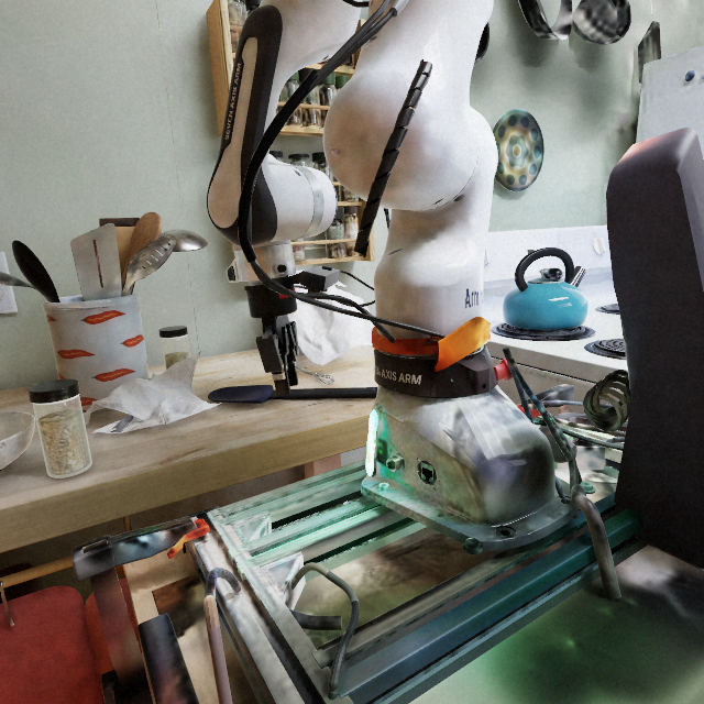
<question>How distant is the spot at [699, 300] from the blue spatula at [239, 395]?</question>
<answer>~637 millimeters</answer>
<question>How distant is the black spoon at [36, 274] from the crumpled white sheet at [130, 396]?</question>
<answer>~231 millimeters</answer>
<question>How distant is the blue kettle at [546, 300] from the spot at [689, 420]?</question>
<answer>~761 millimeters</answer>
